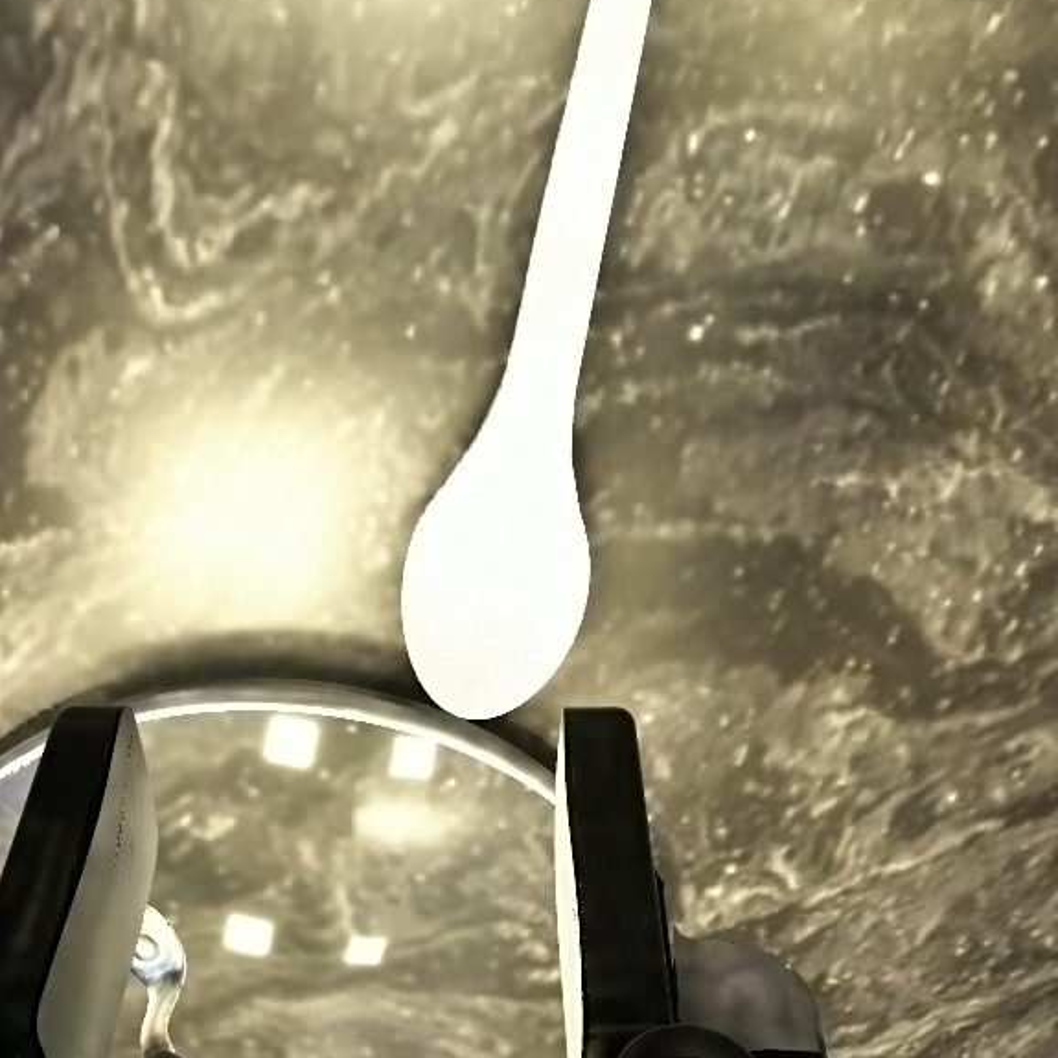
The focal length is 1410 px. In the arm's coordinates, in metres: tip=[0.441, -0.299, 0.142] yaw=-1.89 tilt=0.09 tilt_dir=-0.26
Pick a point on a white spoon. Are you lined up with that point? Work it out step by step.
White spoon: pixel (527, 556)
Where the gripper would land: (399, 323)
Offset right in the image: about 0.023 m
Offset up in the image: about -0.045 m
Image right, in the arm's axes = (cos(yaw), sin(yaw)) = (cos(-1.89), sin(-1.89)) = (-0.314, -0.949)
Image up, in the arm's axes = (-sin(yaw), cos(yaw)) = (0.949, -0.314)
Move = offset right * image right + offset up * image up = 0.023 * (-0.314, -0.949) + (-0.045) * (0.949, -0.314) = (-0.050, -0.008) m
Target = tip + move = (0.441, -0.299) + (-0.050, -0.008) = (0.391, -0.307) m
Distance to move = sqrt((-0.050)^2 + (-0.008)^2) = 0.051 m
Lined up (within 0.02 m)? 0.051 >= 0.02, so no
